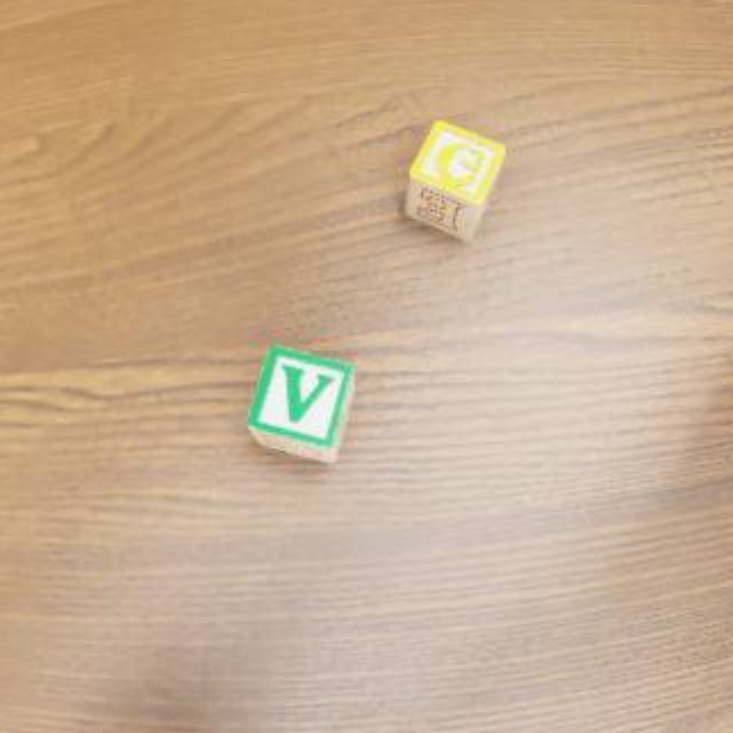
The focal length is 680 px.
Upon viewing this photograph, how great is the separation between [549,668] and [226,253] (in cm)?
20.2

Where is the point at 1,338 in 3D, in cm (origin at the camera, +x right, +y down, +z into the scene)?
(-15.3, -1.1, 25.7)

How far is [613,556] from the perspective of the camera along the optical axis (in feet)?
0.77

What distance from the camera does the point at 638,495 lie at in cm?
24.2

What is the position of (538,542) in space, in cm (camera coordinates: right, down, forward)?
(6.3, 6.4, 23.7)

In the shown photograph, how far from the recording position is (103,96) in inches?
11.60

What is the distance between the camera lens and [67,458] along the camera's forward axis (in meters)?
0.24

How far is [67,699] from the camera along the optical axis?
21.5cm

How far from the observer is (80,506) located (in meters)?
0.24

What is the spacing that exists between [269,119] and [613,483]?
0.21 metres

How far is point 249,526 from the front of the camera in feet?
0.78

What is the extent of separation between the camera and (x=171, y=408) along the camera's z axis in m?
0.25

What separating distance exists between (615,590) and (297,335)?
0.506ft

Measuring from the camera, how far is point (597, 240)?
27.4cm

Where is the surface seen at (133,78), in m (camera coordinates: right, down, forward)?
(-0.112, -0.141, 0.298)

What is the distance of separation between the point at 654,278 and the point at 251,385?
0.17 meters
